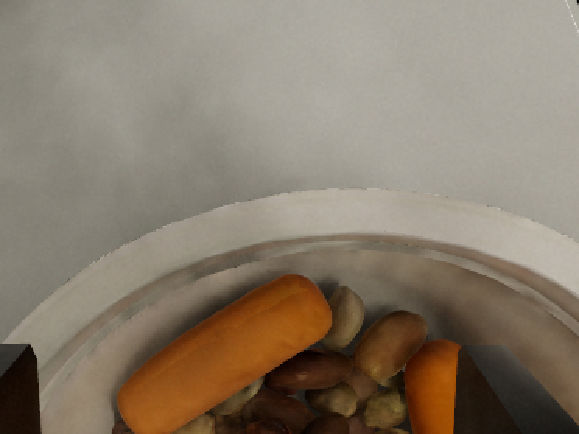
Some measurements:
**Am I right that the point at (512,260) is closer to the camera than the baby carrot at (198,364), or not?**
Yes

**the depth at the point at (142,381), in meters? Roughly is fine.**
About 0.18 meters

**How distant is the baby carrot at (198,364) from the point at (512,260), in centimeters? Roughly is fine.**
About 7 centimeters

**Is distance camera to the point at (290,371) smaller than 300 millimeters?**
Yes

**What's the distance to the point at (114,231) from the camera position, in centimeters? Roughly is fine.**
About 19 centimeters

